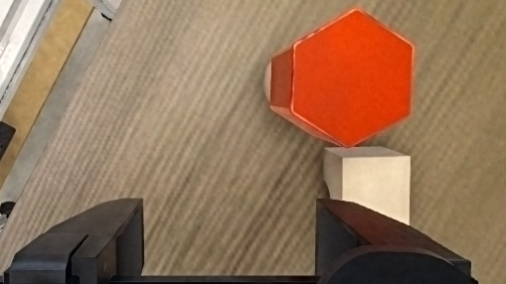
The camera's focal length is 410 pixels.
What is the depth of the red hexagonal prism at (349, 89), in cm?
13.1
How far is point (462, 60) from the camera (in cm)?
20.3
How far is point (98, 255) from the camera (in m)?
0.079
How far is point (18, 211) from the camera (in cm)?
20.6
